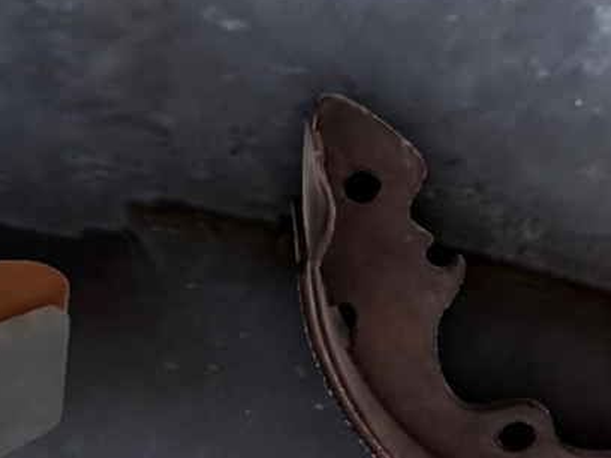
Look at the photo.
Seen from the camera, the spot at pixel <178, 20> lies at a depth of 7.3 inches.
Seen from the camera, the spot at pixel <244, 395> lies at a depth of 9.0 inches.
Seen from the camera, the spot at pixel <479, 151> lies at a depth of 8.0 inches.
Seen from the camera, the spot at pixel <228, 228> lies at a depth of 8.2 inches.
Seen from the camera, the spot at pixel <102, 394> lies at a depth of 8.9 inches.
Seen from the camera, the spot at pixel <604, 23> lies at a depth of 7.5 inches.
